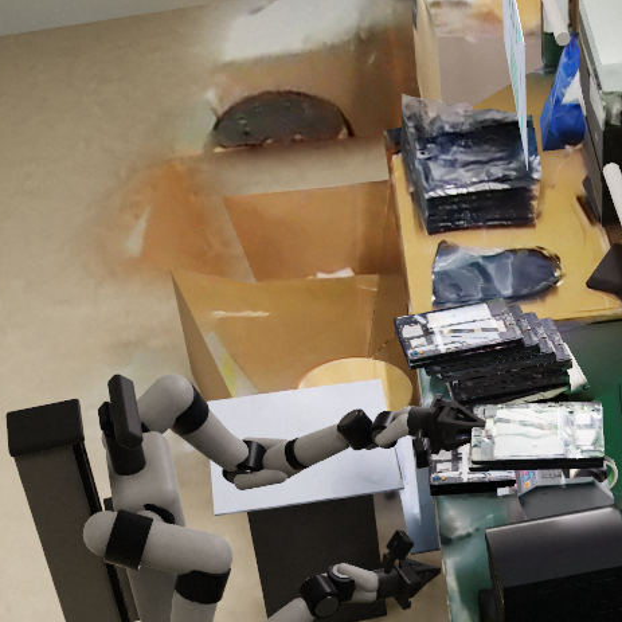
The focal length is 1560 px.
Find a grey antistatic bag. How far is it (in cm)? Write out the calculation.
Location: (492, 276)
Endpoints: (432, 276), (562, 276)
Size in pixels = 562 - 432 = 130 px
Real size ≈ 31.7 cm
Depth = focal length · real size / size in pixels = 1560 · 31.7 / 130 = 380.4 cm
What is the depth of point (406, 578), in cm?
291.0
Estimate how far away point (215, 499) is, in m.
3.46
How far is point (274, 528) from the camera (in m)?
3.72
